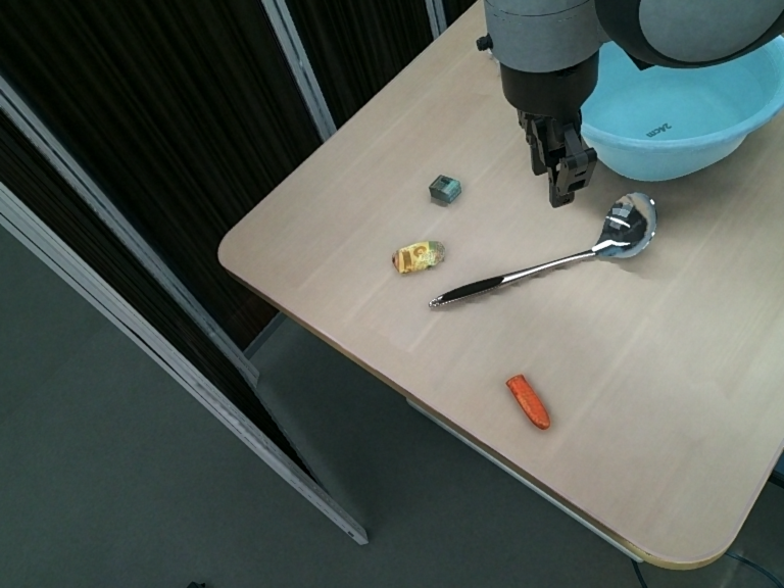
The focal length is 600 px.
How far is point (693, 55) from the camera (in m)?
0.30
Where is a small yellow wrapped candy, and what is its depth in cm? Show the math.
Pixel: (426, 255)
Opposite edges: (393, 263), (445, 250)
Size in the image = sqrt((445 - 393)^2 + (263 - 250)^2) = 54 px
Real size ≈ 6.6 cm
Depth = focal length * real size / size in the image = 600 * 6.6 / 54 = 73.3 cm
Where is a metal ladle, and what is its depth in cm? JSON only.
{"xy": [623, 241], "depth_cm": 67.0}
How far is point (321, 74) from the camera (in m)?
1.36
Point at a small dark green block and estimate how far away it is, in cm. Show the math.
Pixel: (445, 193)
Opposite edges: (431, 183), (459, 194)
Size in the image = sqrt((459 - 431)^2 + (194 - 183)^2) = 30 px
Real size ≈ 3.8 cm
Depth = focal length * real size / size in the image = 600 * 3.8 / 30 = 76.0 cm
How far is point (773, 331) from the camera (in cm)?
57.4
